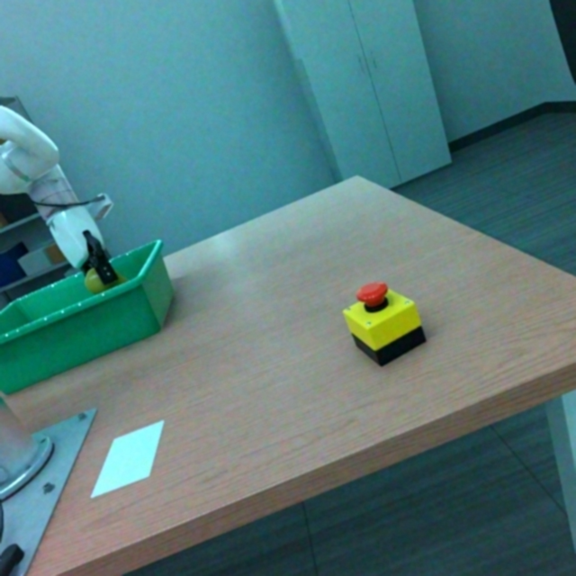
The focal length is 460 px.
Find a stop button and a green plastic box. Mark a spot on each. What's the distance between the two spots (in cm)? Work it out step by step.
Stop button: pixel (375, 314), depth ≈ 54.6 cm
Green plastic box: pixel (63, 329), depth ≈ 88.4 cm
Difference across the image ≈ 54.2 cm
Depth difference = 88.4 - 54.6 = 33.8 cm
Total distance = √(difference across the image² + depth difference²) = √(54.2² + 33.8²) = 63.9 cm
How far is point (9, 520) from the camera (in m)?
0.554
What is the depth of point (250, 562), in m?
1.250
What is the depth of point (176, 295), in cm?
109.8
